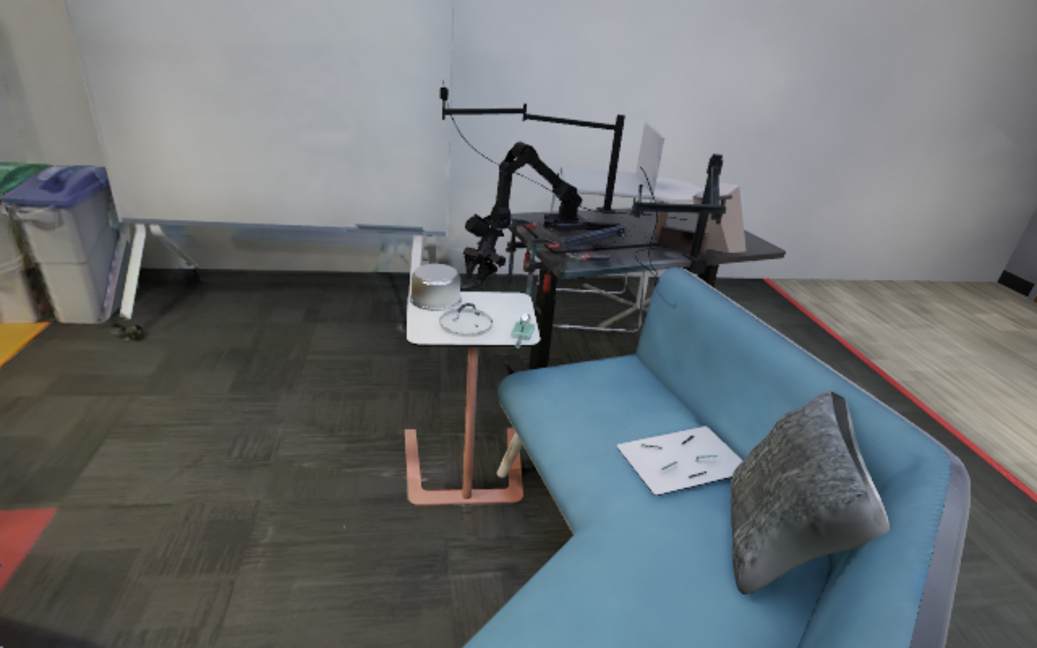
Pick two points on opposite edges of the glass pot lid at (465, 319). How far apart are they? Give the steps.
True size ≈ 16.3 cm
Edges: (439, 319), (492, 319)
Apparent size = 492 − 439 = 53 px
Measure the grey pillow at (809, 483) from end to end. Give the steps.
True size ≈ 32.8 cm
Edges: (731, 517), (863, 460)
Apparent size = √((863 − 731)² + (517 − 460)²) = 144 px
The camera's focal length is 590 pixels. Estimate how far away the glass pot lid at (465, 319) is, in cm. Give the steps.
Distance from the camera = focal length × true size ÷ apparent size = 590 × 16.3 ÷ 53 = 181.5 cm
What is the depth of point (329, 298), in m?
3.240
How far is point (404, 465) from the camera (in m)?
2.137
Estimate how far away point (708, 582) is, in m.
1.249
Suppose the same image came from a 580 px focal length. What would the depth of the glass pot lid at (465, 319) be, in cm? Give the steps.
Distance from the camera = focal length × true size ÷ apparent size = 580 × 16.3 ÷ 53 = 178.4 cm
